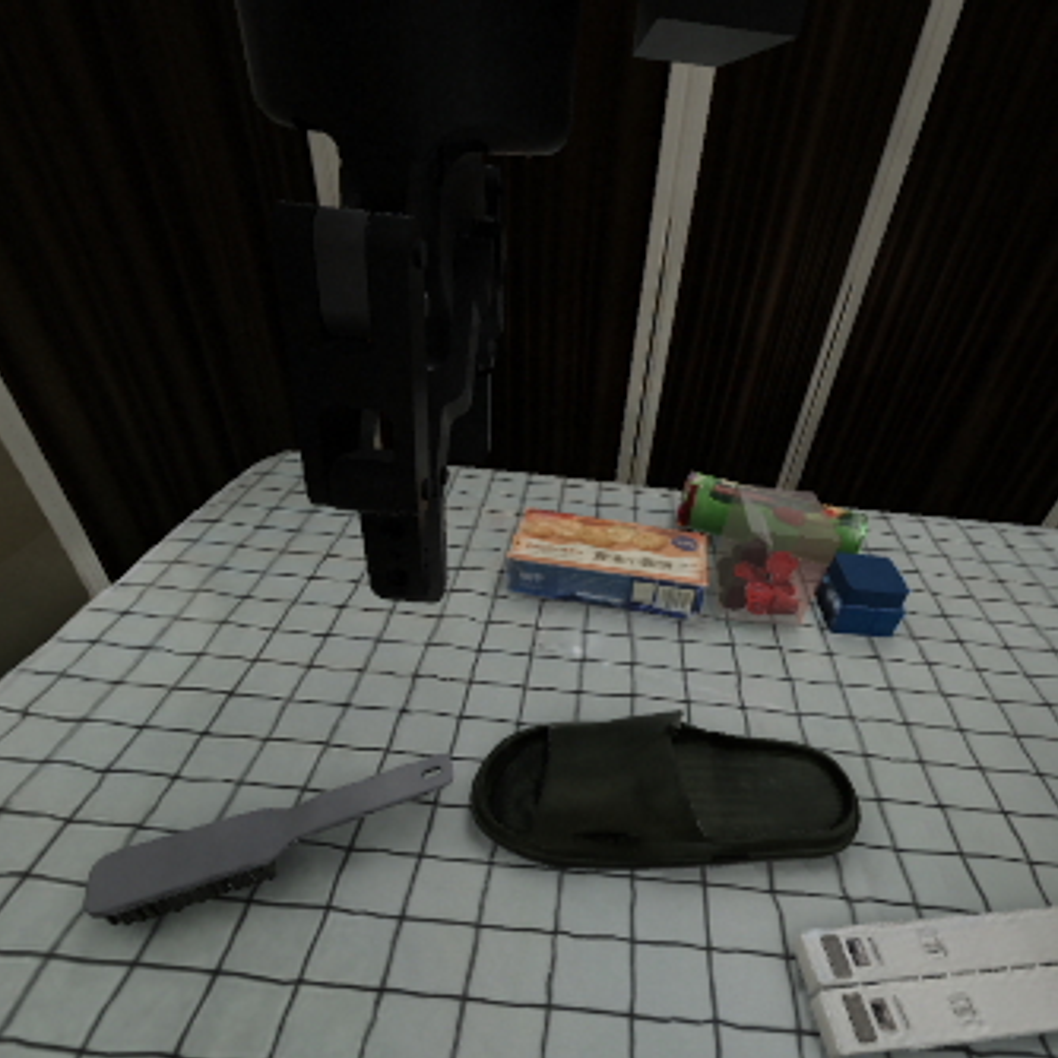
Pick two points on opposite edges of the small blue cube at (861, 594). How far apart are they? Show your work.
Physical span: about 8.1 cm
Endpoints: (857, 635), (865, 554)
Span in pixels = sqrt((865 - 857)^2 + (635 - 554)^2) = 81 px
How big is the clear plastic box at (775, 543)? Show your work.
Physical span: about 13.3 cm
Endpoints: (767, 623), (782, 487)
Span in pixels = sqrt((782 - 767)^2 + (623 - 487)^2) = 137 px
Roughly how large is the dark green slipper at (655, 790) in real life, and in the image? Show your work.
Physical span: about 27.3 cm
Endpoints: (469, 802), (848, 778)
Span in pixels = sqrt((848 - 469)^2 + (802 - 778)^2) = 380 px
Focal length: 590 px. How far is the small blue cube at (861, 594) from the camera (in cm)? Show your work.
Distance from the camera = focal length * physical span / span in pixels = 590 * 8.1 / 81 = 59.0 cm
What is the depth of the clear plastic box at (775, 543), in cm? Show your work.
Distance from the camera = focal length * physical span / span in pixels = 590 * 13.3 / 137 = 57.3 cm
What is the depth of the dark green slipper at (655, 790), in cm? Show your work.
Distance from the camera = focal length * physical span / span in pixels = 590 * 27.3 / 380 = 42.4 cm
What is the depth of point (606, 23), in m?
0.680
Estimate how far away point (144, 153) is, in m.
0.716
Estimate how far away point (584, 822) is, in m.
0.378
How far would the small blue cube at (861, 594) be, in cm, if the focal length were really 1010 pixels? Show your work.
Distance from the camera = focal length * physical span / span in pixels = 1010 * 8.1 / 81 = 101.0 cm
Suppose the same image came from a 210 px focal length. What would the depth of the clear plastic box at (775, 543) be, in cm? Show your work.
Distance from the camera = focal length * physical span / span in pixels = 210 * 13.3 / 137 = 20.4 cm
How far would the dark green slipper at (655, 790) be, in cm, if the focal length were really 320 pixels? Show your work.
Distance from the camera = focal length * physical span / span in pixels = 320 * 27.3 / 380 = 23.0 cm
